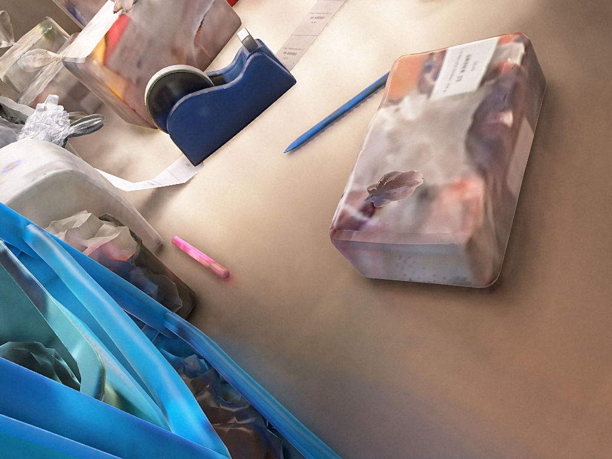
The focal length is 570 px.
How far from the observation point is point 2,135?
0.751 metres

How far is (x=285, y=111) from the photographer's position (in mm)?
631

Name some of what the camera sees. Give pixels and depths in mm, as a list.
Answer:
- blue tape dispenser [190, 122]: 644 mm
- small package [434, 113]: 403 mm
- blue pen [383, 81]: 550 mm

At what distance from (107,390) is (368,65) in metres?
0.465

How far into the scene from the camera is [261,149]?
0.617 m

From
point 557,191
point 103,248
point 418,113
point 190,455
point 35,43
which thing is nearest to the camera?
point 190,455

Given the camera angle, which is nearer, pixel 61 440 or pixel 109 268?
pixel 61 440

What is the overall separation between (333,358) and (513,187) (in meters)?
0.172

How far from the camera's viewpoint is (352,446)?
1.190ft

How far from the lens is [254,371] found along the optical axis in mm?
445

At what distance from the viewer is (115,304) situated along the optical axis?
28.8 centimetres

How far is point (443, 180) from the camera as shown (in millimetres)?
365

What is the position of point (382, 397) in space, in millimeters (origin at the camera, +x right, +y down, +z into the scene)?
(49, 109, 370)

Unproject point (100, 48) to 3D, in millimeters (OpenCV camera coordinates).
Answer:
(-257, -226, 712)

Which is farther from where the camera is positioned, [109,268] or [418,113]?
[109,268]

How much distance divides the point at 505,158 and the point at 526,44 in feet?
0.304

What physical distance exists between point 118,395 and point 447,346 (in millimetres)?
220

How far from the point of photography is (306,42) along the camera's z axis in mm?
689
